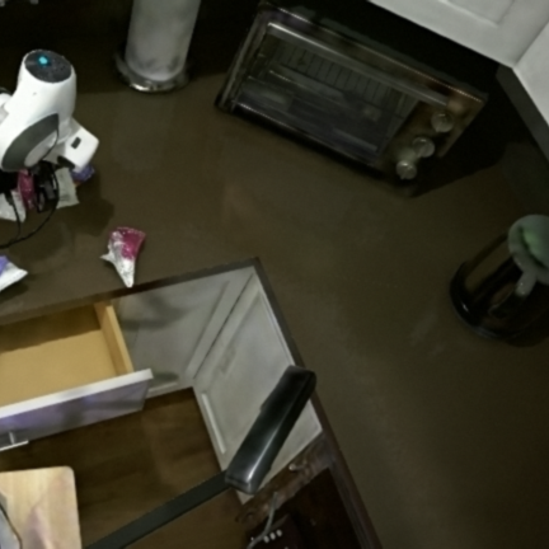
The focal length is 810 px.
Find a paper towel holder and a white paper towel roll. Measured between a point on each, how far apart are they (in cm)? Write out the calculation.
Paper towel holder: at (123, 74), depth ≈ 173.1 cm
White paper towel roll: at (146, 52), depth ≈ 165.4 cm
Offset across the image ≈ 5.8 cm
Depth offset = 173.1 − 165.4 = 7.7 cm
Straight-line distance = √(offset across the image² + depth offset²) = √(5.8² + 7.7²) = 9.6 cm
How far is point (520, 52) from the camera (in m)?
1.28
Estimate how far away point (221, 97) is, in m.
1.70
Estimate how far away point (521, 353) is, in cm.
158.4
